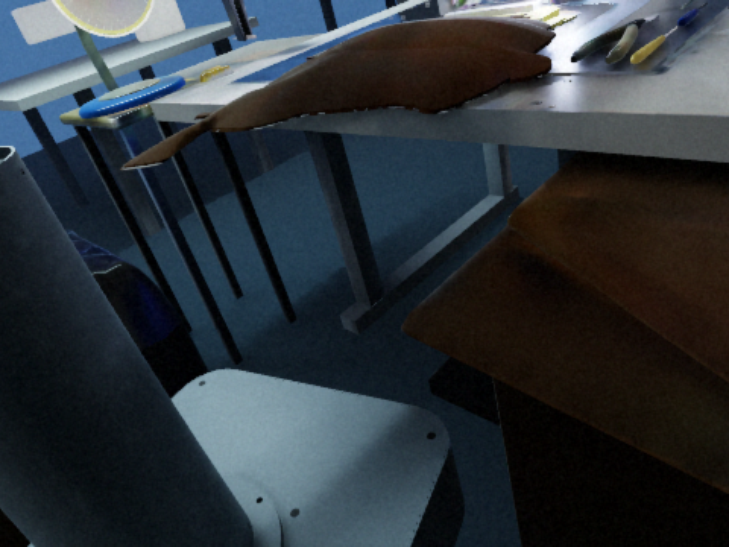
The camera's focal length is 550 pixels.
does the brown block seen at (608, 382) sit further than 23 in away from the lens
Reply YES or NO. NO
What's the z-distance of the pliers seen at (624, 40) from the camera? 25 in
Checking: how far is the point at (97, 116) from my camera right now? 49 in
From the camera, how far is the point at (638, 295)? 16 in
